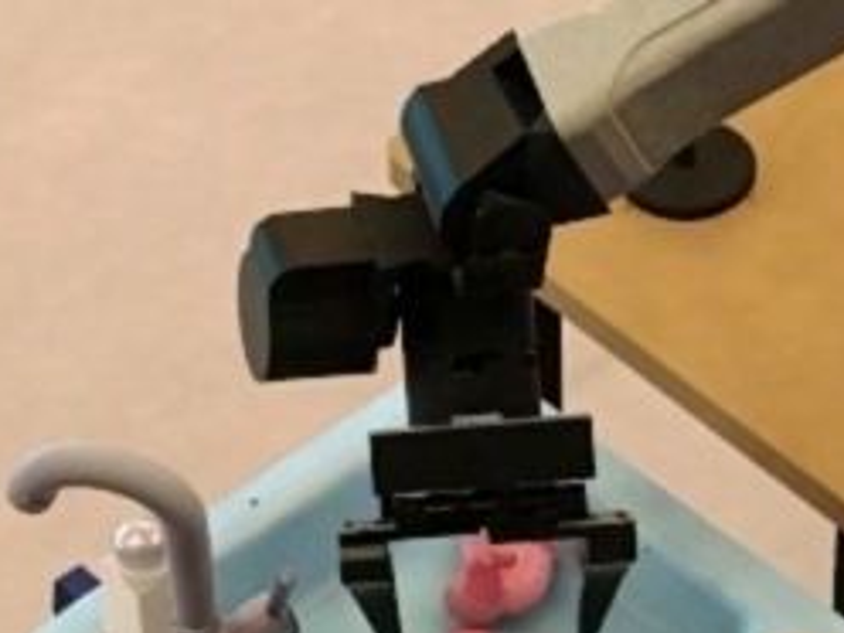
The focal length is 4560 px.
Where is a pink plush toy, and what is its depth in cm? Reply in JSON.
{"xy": [484, 593], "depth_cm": 206.9}
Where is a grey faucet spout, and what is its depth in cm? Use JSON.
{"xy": [151, 488], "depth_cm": 188.8}
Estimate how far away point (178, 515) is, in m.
1.89
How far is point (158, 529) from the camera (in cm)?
196.0
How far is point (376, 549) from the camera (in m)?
1.95
